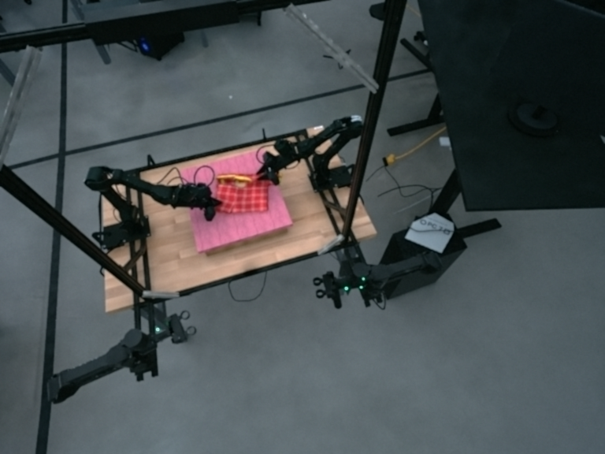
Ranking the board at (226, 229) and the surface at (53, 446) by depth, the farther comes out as the surface at (53, 446).
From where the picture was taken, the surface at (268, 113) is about 10.8 ft away.
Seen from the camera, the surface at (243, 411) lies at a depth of 6.5 ft.
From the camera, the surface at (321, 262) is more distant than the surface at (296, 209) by 2.7 ft.
